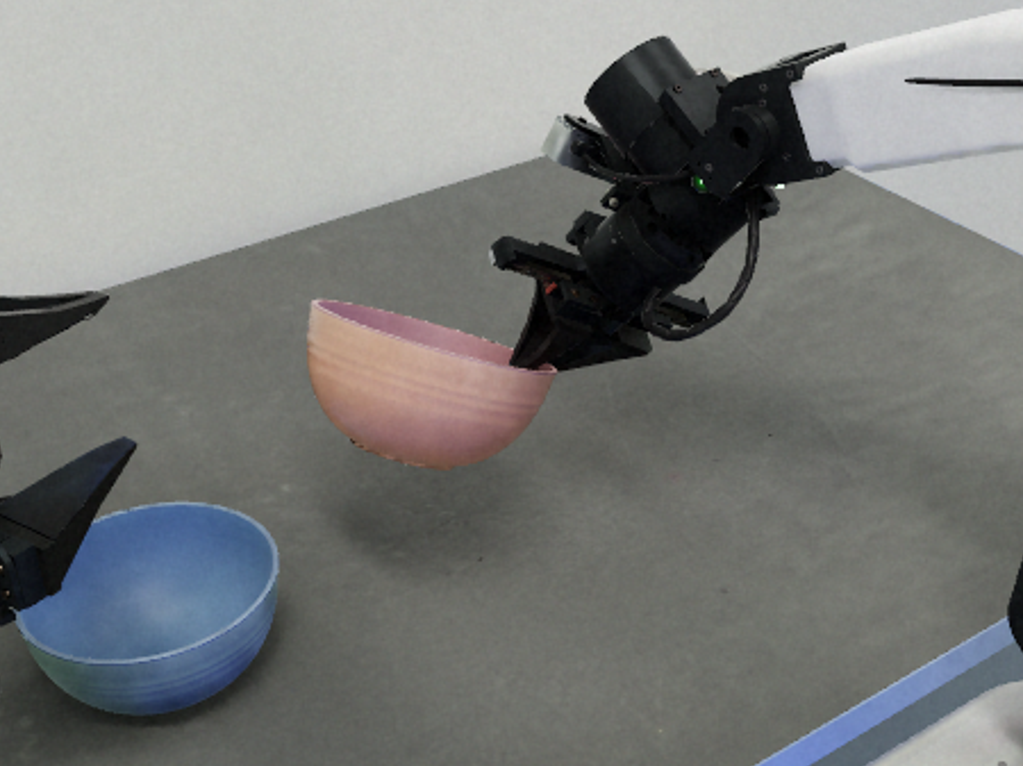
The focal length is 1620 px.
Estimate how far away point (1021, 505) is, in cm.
112.2
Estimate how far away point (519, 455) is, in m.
1.17
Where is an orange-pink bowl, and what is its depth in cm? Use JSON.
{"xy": [410, 419], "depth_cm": 89.1}
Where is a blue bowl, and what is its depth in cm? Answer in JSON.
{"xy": [146, 571], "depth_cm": 100.7}
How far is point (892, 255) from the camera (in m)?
1.44
